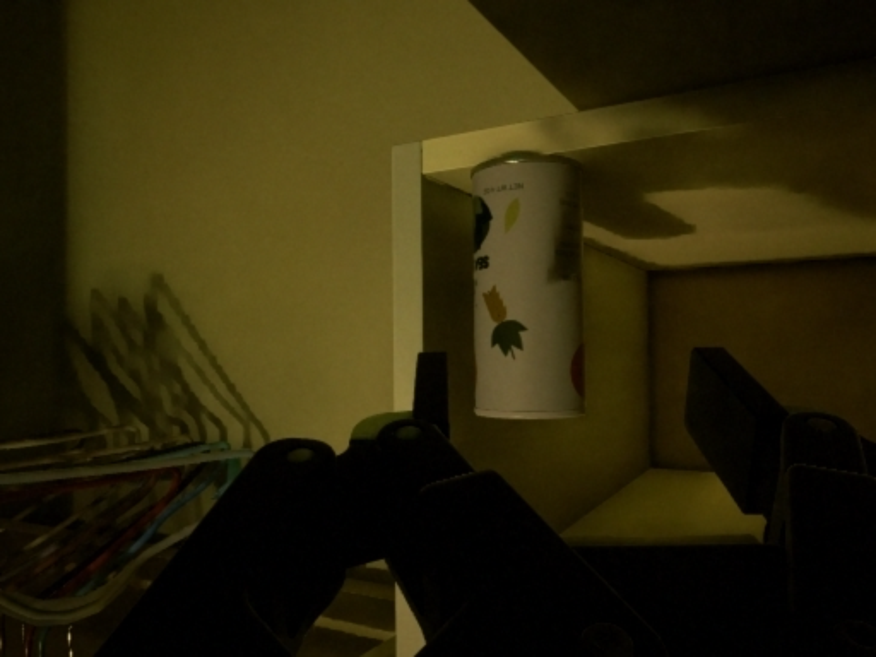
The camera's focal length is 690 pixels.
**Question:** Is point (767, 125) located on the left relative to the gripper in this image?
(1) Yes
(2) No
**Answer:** (2) No

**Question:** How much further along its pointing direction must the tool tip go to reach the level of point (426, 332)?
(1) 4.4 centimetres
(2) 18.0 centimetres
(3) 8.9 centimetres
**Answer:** (3) 8.9 centimetres

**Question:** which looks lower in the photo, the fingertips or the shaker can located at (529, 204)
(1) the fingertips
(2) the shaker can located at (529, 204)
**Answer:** (1) the fingertips

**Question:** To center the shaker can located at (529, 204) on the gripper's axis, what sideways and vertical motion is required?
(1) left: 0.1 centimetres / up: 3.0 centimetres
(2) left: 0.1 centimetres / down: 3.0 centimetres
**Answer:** (1) left: 0.1 centimetres / up: 3.0 centimetres

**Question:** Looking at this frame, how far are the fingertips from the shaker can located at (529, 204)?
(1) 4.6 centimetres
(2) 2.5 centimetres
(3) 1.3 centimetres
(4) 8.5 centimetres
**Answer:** (4) 8.5 centimetres

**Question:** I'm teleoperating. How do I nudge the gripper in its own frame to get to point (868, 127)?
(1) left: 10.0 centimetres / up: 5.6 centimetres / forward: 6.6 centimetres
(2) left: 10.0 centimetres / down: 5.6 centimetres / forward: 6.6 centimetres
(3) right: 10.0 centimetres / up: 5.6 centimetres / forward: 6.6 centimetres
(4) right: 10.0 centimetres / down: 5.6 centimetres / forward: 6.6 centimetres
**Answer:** (3) right: 10.0 centimetres / up: 5.6 centimetres / forward: 6.6 centimetres

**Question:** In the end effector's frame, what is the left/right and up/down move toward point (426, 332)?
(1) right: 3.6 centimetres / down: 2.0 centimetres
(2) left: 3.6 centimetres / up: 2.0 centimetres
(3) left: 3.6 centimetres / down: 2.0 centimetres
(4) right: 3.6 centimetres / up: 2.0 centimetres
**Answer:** (3) left: 3.6 centimetres / down: 2.0 centimetres

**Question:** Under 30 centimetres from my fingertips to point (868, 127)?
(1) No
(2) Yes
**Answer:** (2) Yes

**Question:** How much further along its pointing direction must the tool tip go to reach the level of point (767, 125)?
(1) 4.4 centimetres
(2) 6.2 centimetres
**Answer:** (2) 6.2 centimetres

